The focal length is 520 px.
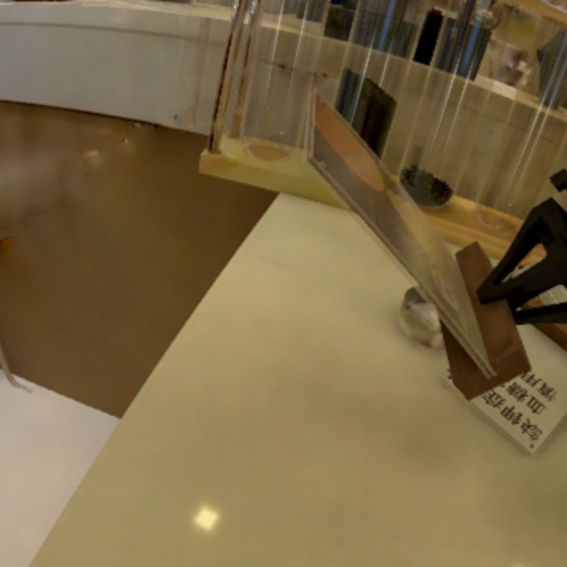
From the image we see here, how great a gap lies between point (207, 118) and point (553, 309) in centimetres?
82.1

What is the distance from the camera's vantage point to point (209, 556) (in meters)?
0.31

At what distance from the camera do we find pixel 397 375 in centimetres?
50.8

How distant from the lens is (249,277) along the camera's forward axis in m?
0.60

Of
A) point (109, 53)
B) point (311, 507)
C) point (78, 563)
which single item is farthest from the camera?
point (109, 53)

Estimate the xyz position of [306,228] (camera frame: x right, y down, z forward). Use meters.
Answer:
(0.032, -0.077, 0.732)

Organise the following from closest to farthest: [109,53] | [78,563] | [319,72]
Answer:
[78,563] → [319,72] → [109,53]

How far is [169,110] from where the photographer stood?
39.70 inches

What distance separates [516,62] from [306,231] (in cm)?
91.0

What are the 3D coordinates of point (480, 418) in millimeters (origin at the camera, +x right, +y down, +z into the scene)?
(196, 128, 479)

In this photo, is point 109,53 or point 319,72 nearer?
point 319,72

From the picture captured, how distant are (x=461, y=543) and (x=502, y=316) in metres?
0.18

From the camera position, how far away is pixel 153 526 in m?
0.32

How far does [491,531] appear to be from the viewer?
1.208ft

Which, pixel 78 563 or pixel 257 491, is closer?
pixel 78 563

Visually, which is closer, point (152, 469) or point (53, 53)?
point (152, 469)

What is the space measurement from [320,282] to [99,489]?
0.36 metres

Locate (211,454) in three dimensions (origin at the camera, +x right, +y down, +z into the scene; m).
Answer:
(-0.056, 0.131, 0.384)

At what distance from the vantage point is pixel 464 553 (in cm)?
34.7

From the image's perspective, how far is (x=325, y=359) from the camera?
0.51m

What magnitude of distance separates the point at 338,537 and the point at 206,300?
0.951ft

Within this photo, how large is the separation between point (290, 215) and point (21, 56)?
0.78m

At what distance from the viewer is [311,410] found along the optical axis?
1.461 ft
